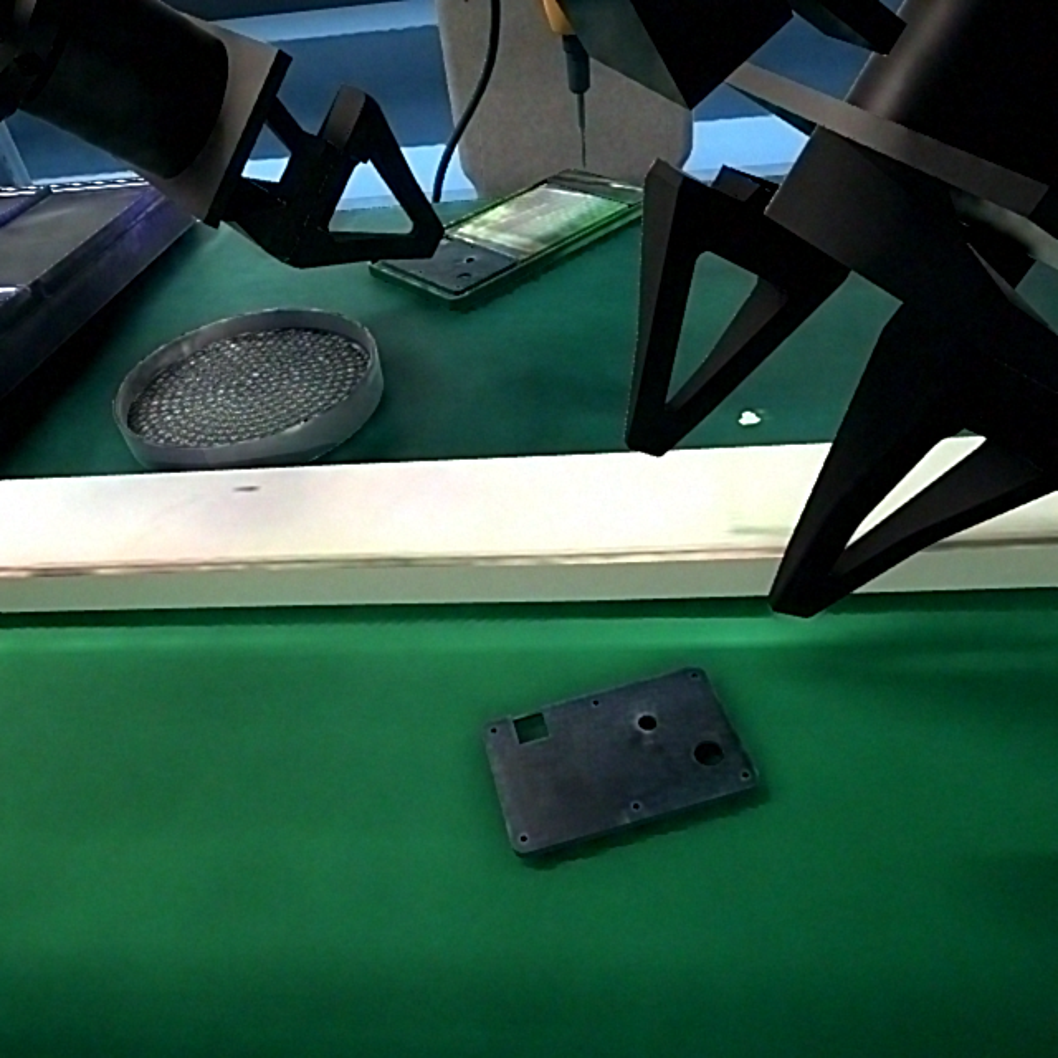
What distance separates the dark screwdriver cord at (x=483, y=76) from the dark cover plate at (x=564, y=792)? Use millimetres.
436 mm
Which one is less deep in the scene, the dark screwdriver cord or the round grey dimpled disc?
The round grey dimpled disc
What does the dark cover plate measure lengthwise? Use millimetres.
70 mm
